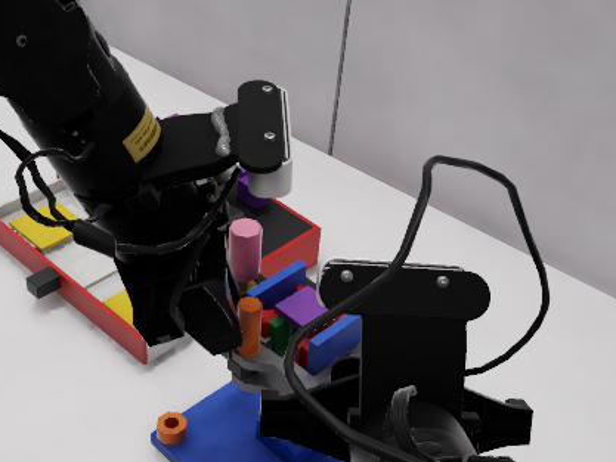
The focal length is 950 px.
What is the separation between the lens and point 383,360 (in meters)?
0.45

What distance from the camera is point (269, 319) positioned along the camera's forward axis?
1.986ft

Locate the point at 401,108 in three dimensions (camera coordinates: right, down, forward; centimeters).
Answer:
(8.9, -11.7, 91.0)

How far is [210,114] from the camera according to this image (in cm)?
51.1

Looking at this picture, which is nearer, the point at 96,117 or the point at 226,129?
the point at 96,117

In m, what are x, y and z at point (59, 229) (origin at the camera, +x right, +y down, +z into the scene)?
(-0.217, -0.001, 0.843)

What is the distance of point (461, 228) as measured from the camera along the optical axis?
0.92 metres

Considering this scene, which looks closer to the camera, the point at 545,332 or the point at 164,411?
the point at 164,411

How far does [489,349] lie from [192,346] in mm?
245

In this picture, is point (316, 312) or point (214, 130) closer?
point (214, 130)

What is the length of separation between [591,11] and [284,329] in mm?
359

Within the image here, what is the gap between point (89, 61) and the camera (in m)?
0.45

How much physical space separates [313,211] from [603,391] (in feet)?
1.04

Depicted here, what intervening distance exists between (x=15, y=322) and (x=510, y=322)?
41.2 centimetres

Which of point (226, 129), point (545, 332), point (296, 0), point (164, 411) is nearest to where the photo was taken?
point (226, 129)

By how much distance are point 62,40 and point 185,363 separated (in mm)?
376

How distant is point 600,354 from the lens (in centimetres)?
79.4

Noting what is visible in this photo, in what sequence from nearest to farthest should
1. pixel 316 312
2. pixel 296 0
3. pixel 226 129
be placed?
pixel 226 129 → pixel 316 312 → pixel 296 0

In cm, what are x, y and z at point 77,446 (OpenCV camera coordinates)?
(-16.4, 15.3, 68.0)

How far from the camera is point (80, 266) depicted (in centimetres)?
81.2

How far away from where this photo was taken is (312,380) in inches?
22.92

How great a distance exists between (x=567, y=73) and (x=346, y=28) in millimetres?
229

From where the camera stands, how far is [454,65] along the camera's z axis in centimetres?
84.9
